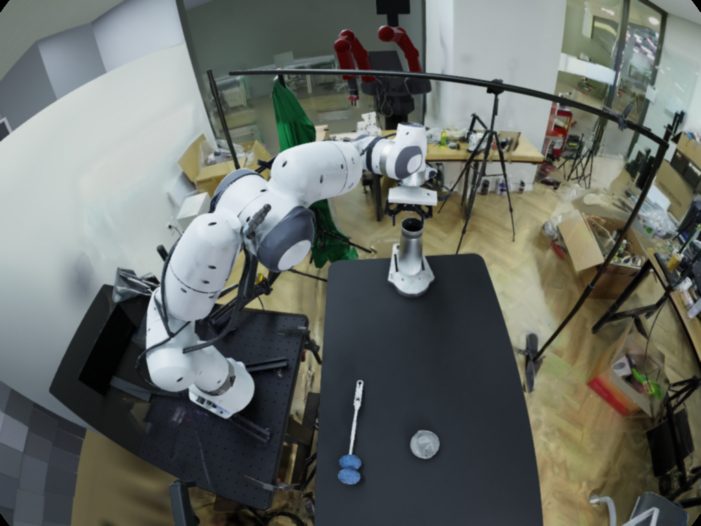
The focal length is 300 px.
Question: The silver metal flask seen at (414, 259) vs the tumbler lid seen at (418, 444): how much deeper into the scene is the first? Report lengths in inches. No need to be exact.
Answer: About 14 inches.

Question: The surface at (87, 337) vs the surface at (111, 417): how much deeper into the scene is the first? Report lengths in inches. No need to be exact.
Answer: About 10 inches.

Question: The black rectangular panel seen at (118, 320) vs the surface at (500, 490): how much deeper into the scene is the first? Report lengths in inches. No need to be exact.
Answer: About 11 inches.

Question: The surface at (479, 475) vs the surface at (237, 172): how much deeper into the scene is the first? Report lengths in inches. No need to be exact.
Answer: About 7 inches.

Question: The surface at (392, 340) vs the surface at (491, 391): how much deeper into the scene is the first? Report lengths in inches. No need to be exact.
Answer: About 7 inches.

